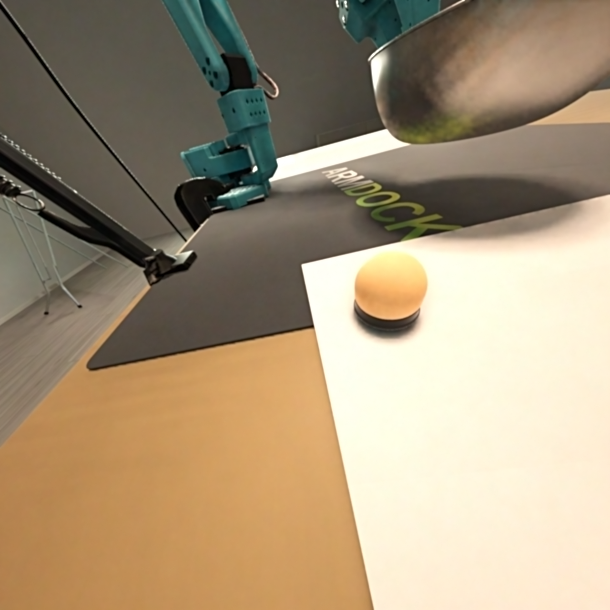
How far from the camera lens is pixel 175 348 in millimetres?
89

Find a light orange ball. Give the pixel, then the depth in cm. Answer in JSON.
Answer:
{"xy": [389, 293], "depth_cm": 6.0}

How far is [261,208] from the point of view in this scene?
0.234 metres

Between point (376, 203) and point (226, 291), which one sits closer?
point (226, 291)

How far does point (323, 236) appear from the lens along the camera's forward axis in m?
0.143

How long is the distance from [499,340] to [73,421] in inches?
6.48

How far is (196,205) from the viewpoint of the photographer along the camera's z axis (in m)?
0.247

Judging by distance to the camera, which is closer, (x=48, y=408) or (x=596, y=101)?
(x=48, y=408)

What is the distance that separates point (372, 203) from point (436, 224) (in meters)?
0.070

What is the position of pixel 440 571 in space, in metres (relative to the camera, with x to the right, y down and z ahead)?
(0.026, 0.051, 0.035)

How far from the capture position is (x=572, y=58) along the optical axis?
65 mm

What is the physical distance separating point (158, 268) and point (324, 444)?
0.541ft

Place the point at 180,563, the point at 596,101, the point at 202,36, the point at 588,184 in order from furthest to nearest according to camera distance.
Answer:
the point at 596,101 > the point at 202,36 > the point at 588,184 > the point at 180,563

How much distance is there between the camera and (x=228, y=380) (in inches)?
2.89

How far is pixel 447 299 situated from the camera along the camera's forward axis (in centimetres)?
7.6

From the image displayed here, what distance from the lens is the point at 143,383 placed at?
0.081m

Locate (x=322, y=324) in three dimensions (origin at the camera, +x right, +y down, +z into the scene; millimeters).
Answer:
(8, 9, 80)

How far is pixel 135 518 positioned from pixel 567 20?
201mm
